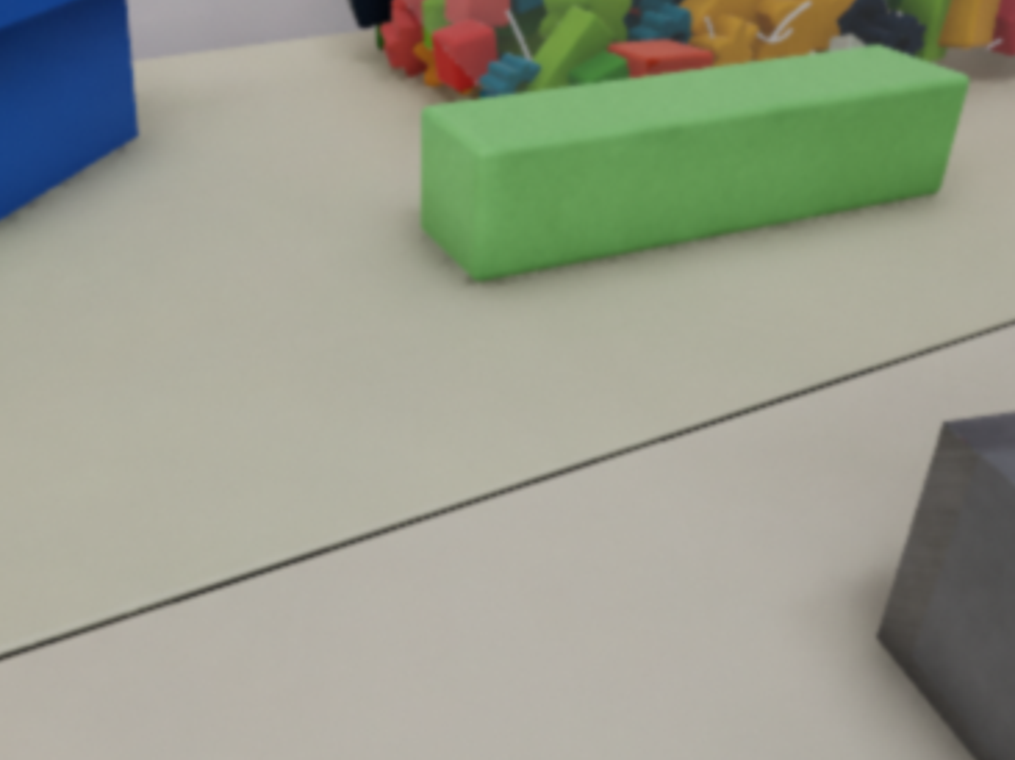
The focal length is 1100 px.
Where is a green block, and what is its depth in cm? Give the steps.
Pixel: (783, 162)
Edge pixels: (421, 198), (956, 125)
Size in pixels = sqrt((956 - 421)^2 + (198 - 125)^2) = 540 px
Real size ≈ 18.9 cm
Distance = focal length * real size / size in pixels = 1100 * 18.9 / 540 = 38.5 cm
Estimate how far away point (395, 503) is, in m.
0.247
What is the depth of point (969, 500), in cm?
17.9
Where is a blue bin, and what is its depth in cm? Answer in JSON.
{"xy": [29, 42], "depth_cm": 37.1}
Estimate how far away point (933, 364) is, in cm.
29.6
